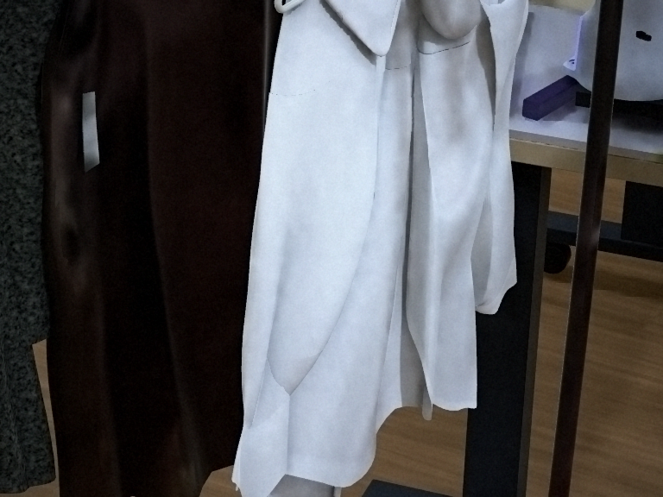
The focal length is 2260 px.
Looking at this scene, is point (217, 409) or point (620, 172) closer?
point (217, 409)

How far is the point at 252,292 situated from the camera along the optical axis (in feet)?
6.775

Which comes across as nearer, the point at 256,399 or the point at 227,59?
the point at 256,399

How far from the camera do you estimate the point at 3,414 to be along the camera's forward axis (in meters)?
2.383

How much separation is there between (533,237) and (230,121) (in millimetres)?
756

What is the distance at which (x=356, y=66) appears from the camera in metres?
2.086

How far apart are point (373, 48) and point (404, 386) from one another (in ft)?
1.486

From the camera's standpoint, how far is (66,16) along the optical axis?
225.5 centimetres

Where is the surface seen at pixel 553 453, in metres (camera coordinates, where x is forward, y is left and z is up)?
(2.039, -0.201, -0.185)

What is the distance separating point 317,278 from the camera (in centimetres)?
212.0

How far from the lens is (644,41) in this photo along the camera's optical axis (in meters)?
2.909

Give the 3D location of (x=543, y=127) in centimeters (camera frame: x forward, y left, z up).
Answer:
(294.1, -27.6, 15.8)

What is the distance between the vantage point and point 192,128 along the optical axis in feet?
7.847

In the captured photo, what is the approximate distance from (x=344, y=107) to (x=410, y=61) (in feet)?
0.488

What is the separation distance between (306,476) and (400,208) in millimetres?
280

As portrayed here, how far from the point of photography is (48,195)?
2327mm

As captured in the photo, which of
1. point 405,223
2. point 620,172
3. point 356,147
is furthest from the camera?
point 620,172
